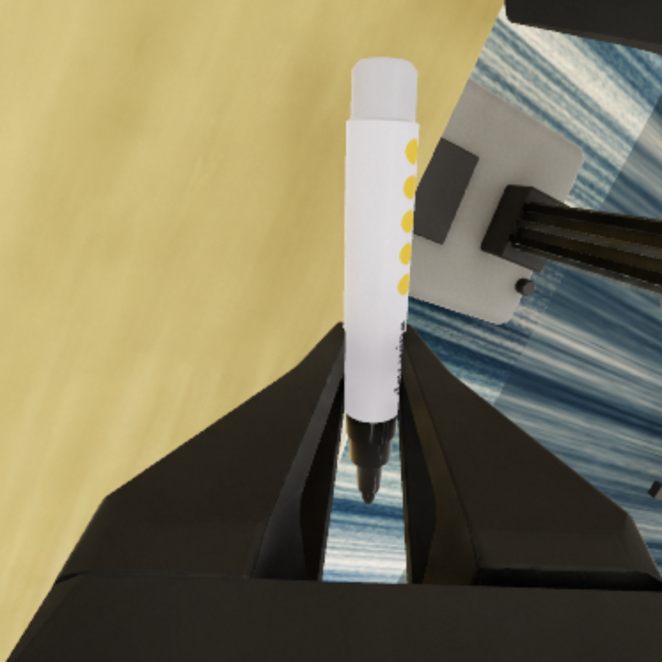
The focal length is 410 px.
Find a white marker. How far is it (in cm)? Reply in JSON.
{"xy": [375, 249], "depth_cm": 9.4}
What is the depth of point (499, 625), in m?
0.036
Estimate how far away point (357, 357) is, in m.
0.104
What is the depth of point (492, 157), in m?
0.874
